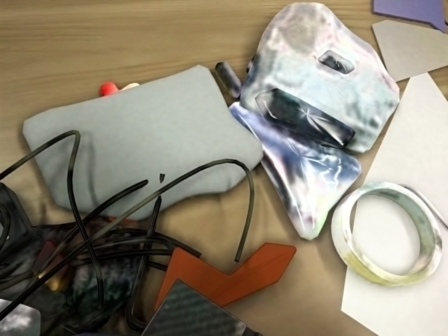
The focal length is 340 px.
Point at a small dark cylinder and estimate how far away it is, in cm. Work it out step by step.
Pixel: (229, 81)
Opposite edges: (218, 62), (239, 94)
Size in pixels = √((239 - 218)² + (94 - 62)²) = 38 px
Actual size ≈ 4.2 cm
Distance = focal length · actual size / size in pixels = 340 · 4.2 / 38 = 37.6 cm
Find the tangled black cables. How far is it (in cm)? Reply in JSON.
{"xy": [38, 312], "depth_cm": 23.7}
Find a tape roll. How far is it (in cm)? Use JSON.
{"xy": [351, 255], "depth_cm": 30.1}
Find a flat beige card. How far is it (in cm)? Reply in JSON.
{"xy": [406, 51], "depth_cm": 43.5}
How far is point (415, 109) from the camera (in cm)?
40.1
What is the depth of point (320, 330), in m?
0.293
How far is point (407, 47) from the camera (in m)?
0.439
